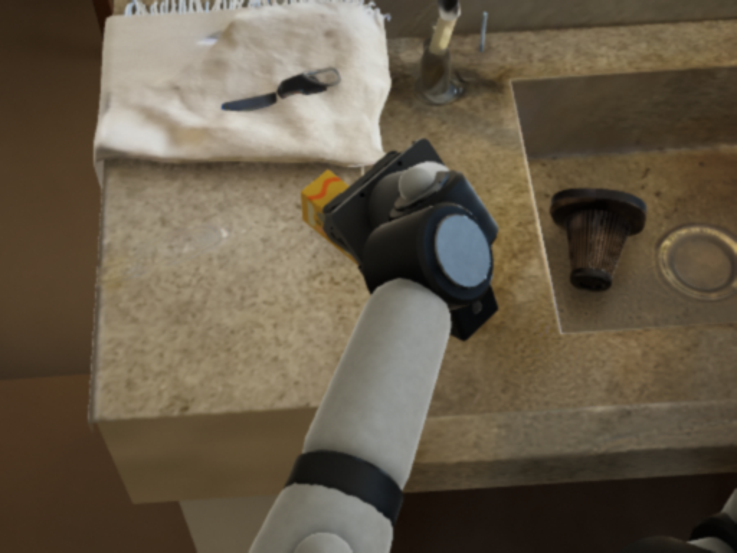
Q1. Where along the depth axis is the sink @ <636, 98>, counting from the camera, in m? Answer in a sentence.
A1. It's roughly 1.37 meters from the lens.

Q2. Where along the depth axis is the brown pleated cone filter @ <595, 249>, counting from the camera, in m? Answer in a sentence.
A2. It's roughly 1.32 meters from the lens.

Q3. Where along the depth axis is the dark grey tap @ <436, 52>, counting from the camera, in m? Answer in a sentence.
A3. It's roughly 1.27 meters from the lens.

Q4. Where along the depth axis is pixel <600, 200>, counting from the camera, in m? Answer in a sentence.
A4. It's roughly 1.31 meters from the lens.

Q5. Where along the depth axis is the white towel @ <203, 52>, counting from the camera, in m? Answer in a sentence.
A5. It's roughly 1.16 meters from the lens.

